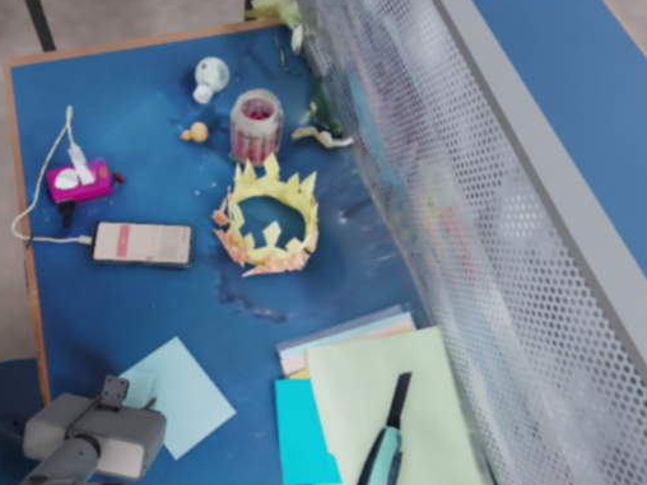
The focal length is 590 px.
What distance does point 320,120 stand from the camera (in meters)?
1.115

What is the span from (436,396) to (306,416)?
0.193 m

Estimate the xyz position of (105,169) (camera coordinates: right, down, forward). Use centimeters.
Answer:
(-36.5, -12.1, 96.7)

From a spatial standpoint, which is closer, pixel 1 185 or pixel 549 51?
pixel 549 51

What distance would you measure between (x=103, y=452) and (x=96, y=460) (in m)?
0.027

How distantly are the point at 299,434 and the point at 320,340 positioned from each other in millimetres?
146

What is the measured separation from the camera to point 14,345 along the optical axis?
156.9 cm

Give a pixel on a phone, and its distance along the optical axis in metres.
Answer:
[176,241], 0.950 metres

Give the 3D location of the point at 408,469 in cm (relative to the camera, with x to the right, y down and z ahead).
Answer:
(11.6, 31.5, 82.3)

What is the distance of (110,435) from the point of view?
2.017 ft

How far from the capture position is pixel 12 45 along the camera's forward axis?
2.104 meters

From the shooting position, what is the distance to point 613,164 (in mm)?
1167

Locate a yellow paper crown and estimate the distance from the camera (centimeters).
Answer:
[296, 253], 92.9 centimeters

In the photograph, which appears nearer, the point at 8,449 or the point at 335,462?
the point at 335,462

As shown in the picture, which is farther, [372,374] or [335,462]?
[372,374]

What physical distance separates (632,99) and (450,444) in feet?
2.711

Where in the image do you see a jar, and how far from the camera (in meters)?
[256, 143], 0.986 meters

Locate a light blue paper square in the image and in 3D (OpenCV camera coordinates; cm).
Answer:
(185, 407), at (-19.8, 23.8, 82.7)

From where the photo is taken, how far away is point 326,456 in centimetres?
81.7

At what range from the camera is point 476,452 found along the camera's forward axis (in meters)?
0.844

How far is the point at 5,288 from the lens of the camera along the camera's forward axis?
1647 millimetres

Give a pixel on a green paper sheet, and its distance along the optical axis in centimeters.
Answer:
[451, 476], 82.6 centimeters
